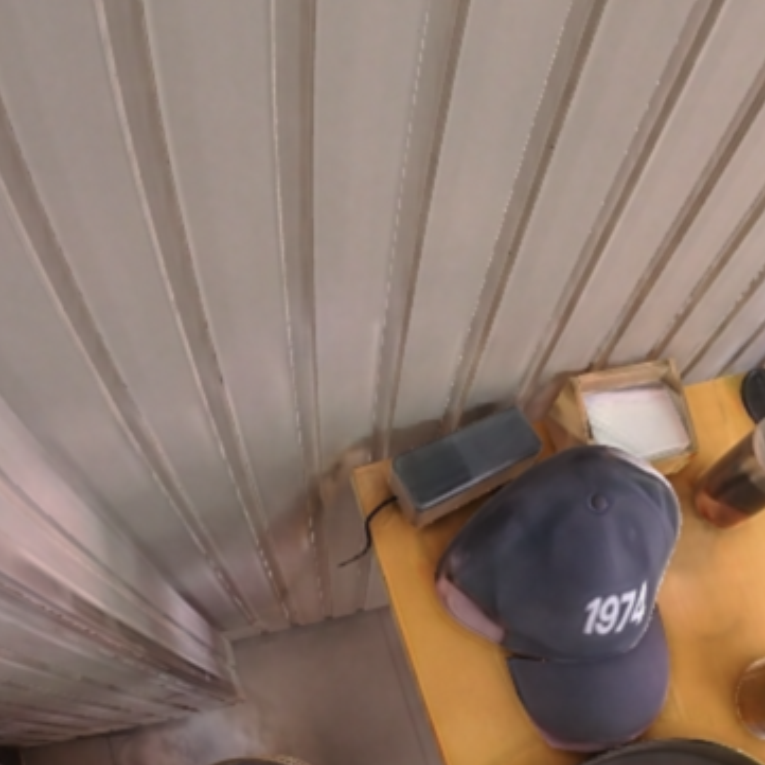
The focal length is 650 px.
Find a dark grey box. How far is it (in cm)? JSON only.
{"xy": [427, 479], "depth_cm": 53.1}
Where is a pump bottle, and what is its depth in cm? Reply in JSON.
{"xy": [753, 460], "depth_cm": 51.9}
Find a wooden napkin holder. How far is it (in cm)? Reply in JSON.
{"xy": [571, 418], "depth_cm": 57.3}
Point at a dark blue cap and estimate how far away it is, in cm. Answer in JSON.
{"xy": [509, 566], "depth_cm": 49.7}
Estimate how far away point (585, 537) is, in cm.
49.2
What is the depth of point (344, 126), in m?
0.27
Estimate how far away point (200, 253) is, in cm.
31.3
